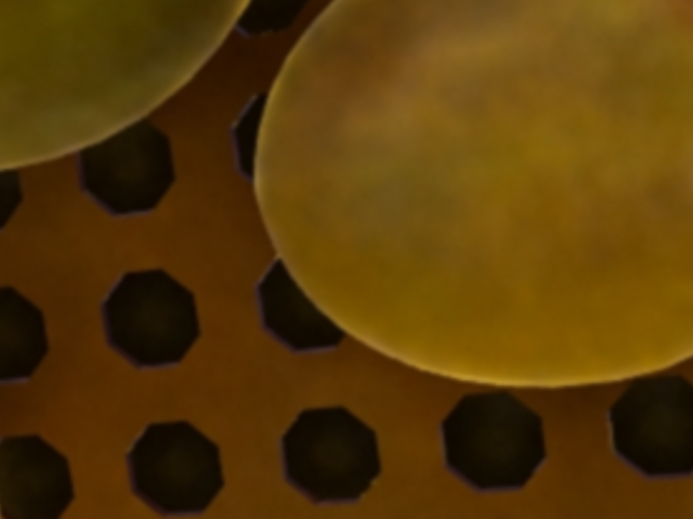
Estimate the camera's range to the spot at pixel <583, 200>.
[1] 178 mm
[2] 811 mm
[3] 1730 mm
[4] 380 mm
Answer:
[1] 178 mm
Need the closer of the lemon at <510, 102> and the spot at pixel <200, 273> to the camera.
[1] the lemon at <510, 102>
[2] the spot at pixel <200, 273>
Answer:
[1] the lemon at <510, 102>
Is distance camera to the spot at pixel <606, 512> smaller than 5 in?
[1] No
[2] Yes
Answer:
[1] No
